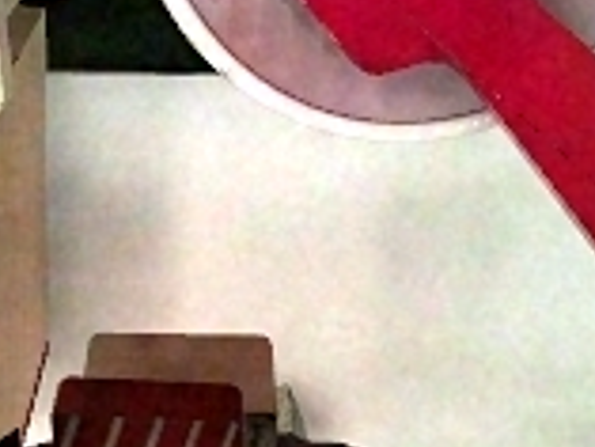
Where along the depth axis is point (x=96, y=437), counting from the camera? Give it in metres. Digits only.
0.113

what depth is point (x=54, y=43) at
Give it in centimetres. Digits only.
26.8

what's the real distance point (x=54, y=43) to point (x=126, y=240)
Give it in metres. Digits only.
0.067

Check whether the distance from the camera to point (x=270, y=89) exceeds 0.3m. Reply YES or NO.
NO.

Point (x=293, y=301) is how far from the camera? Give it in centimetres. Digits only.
31.0

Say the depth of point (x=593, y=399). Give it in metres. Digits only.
0.341

